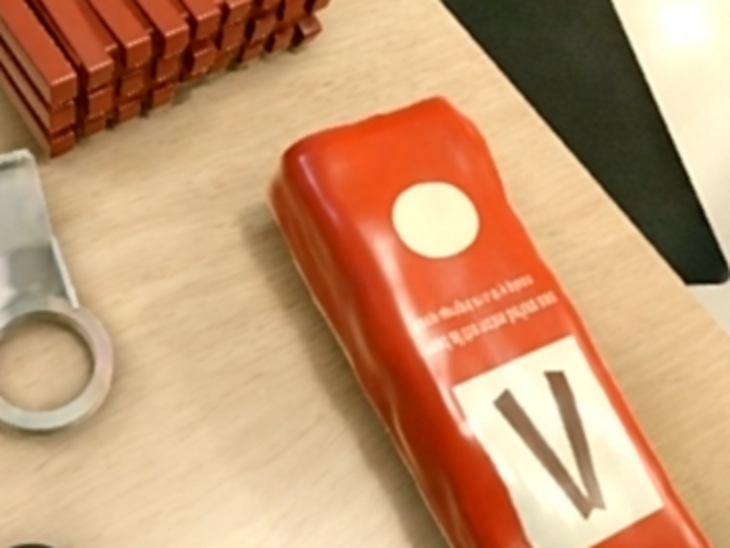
Seen from the camera, point x=697, y=360 lies at a depth of 531 mm.
Point x=19, y=265 appears at a camera distance of 433 mm.
In camera coordinates, point x=242, y=367 has a depth of 452 mm.
